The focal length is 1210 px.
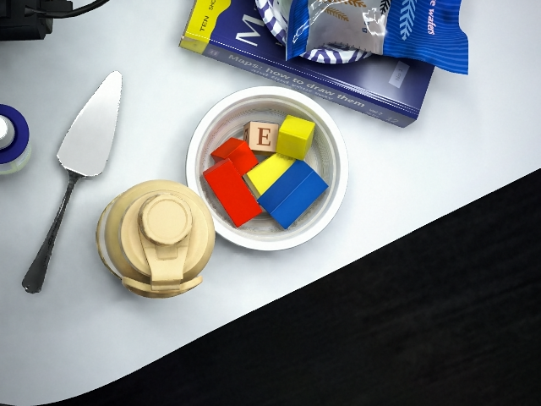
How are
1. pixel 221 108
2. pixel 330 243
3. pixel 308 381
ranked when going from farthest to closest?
pixel 308 381, pixel 330 243, pixel 221 108

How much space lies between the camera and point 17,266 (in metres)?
1.157

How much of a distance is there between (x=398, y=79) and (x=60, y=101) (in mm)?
329

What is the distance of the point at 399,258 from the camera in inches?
79.62

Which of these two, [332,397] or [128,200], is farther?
[332,397]

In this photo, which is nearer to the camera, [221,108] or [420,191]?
[221,108]

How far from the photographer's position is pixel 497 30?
49.17 inches

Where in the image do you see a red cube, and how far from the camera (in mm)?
(245, 158), 1158 mm

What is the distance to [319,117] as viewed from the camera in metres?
1.151

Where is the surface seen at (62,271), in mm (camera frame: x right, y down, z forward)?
(-200, 66, 1164)

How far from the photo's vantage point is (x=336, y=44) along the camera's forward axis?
3.794 feet

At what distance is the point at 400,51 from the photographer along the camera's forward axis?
3.656ft

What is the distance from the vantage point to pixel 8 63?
116.3cm

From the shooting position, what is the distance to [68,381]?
116.1 cm

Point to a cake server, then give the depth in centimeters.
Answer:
[101,110], 116.8 centimeters

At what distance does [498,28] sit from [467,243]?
838 millimetres

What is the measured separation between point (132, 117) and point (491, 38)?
378 mm

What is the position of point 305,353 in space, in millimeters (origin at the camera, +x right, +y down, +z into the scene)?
(58, 247, 1989)

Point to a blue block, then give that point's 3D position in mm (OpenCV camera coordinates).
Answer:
(277,204), at (7, 1, 1142)

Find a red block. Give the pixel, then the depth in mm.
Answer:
(222, 187), 1135 mm

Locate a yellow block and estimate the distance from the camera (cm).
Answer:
(297, 140), 114.3 cm

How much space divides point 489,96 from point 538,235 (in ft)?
2.851
